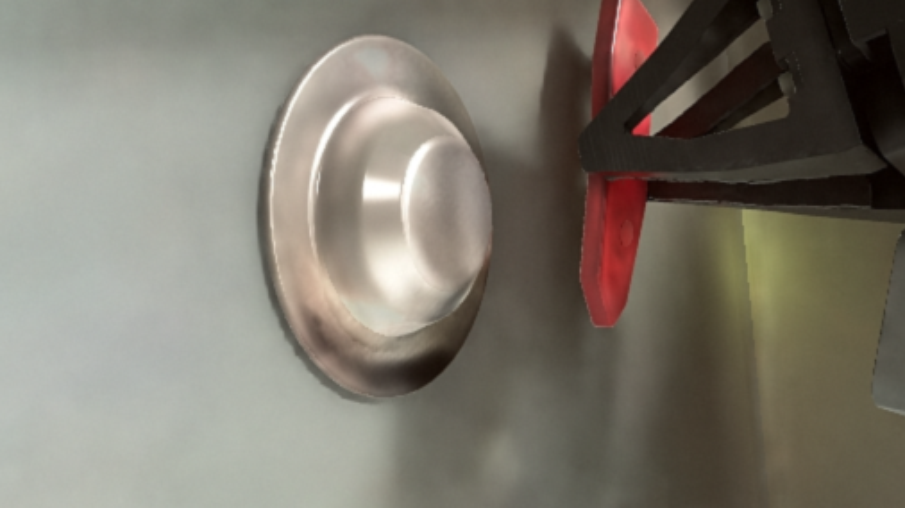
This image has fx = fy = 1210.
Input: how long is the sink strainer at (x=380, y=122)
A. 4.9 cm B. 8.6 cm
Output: B
